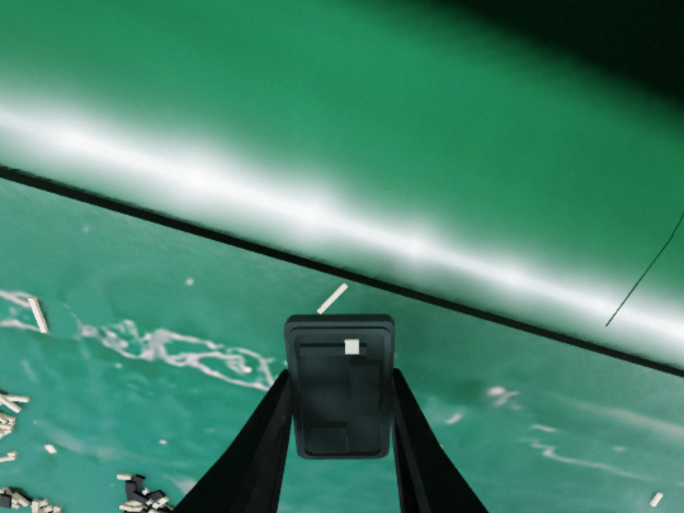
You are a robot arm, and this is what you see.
- What's the z-distance of the surface at (654, 52) from the camera? In cm, please. A rough figure will do. Number only.
= 11
- Give the 3D distance separating the surface at (654, 52) and the surface at (345, 3). In cm, please. A rough figure will do. Number only.
= 15
- From the camera, how far is the surface at (296, 85)? In cm, please. A rough figure will do. Number only.
= 12
